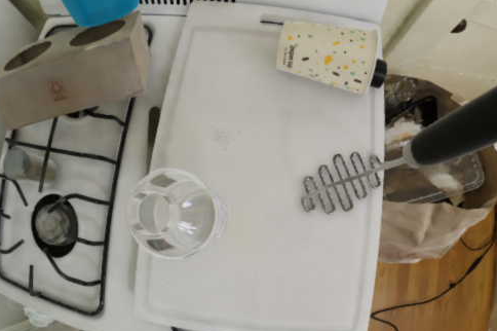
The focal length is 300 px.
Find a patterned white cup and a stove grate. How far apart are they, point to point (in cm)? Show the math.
Patterned white cup: at (338, 47), depth ~ 32.1 cm
Stove grate: at (16, 246), depth ~ 32.0 cm
Offset across the image ~ 51.6 cm
Depth offset = 32.1 - 32.0 = 0.1 cm
Total distance = sqrt(offset across the image**2 + depth offset**2) = sqrt(51.6**2 + 0.1**2) = 51.6 cm
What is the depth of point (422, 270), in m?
1.24
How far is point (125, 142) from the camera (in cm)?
39.8
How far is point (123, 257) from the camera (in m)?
0.36
